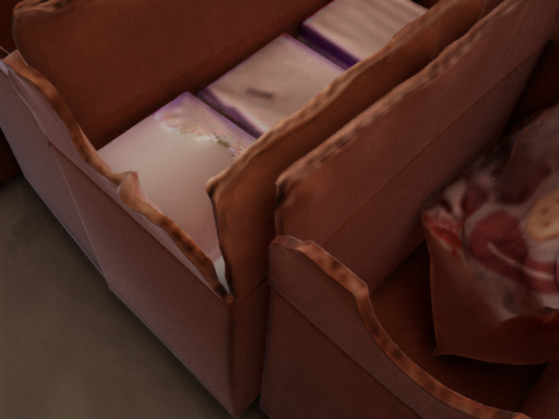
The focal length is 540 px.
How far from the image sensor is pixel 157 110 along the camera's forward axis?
252 mm

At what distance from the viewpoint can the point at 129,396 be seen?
302mm

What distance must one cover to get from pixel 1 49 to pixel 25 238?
0.19 metres

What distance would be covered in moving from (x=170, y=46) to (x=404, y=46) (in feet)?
0.34

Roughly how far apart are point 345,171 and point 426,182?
0.386 ft

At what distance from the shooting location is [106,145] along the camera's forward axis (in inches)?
9.45

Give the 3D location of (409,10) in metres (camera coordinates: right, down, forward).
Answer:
(0.074, -0.114, 0.311)

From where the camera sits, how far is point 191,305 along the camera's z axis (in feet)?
0.70

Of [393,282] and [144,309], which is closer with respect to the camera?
[144,309]

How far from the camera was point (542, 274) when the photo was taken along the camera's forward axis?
21.8 cm

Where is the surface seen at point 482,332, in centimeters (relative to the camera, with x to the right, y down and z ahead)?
(9.8, 6.0, 26.3)

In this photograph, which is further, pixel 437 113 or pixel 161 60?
pixel 161 60

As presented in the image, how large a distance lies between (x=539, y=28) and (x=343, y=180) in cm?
14.8

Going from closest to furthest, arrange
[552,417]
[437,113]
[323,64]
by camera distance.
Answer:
[437,113], [552,417], [323,64]

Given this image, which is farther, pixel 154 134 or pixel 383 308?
pixel 383 308

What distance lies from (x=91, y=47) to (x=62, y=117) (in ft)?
0.15

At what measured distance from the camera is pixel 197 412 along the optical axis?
29.9 centimetres

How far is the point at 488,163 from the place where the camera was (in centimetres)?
31.6

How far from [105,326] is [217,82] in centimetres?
16.0

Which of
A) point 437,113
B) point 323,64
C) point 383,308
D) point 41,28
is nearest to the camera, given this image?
point 41,28

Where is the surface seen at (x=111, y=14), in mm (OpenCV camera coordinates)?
(-63, -74, 206)

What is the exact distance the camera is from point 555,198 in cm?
22.6

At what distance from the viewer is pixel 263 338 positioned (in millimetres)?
242
